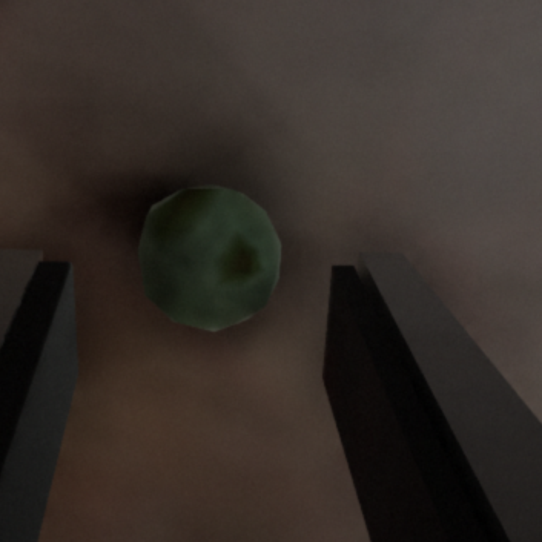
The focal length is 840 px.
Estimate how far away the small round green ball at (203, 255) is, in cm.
7.6
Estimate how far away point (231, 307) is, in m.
0.075
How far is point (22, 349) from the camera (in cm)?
6.2
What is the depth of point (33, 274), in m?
0.075
